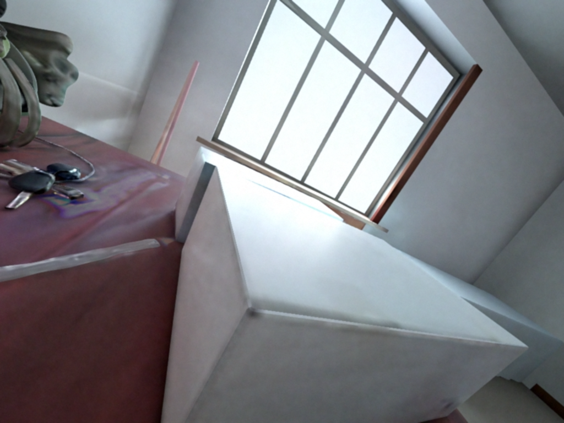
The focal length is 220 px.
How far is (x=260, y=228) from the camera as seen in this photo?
0.160 m

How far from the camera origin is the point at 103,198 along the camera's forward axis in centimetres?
33.5

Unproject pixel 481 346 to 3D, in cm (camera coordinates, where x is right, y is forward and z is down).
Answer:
(17.2, 18.7, 11.7)

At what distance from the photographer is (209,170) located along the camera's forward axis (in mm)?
300

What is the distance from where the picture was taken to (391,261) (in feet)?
0.965

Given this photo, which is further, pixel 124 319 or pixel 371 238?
pixel 371 238

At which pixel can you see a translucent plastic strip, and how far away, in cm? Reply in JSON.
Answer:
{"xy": [19, 270], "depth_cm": 17.9}

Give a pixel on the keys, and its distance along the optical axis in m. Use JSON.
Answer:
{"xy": [37, 177], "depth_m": 0.278}

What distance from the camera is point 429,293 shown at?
241mm

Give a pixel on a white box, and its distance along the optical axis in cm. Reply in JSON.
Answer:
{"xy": [297, 306], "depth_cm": 9.8}

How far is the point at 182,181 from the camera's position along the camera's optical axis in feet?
1.889

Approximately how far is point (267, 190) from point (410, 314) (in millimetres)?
214

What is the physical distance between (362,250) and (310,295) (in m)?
0.172

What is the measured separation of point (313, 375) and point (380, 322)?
0.156 ft

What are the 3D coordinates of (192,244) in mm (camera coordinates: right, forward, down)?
(-102, 248, 38)

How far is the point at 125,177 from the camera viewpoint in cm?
43.6

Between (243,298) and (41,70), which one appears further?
(41,70)

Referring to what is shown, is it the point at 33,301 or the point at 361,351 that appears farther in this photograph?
the point at 33,301

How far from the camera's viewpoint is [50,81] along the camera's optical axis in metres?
0.402

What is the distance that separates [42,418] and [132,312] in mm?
82
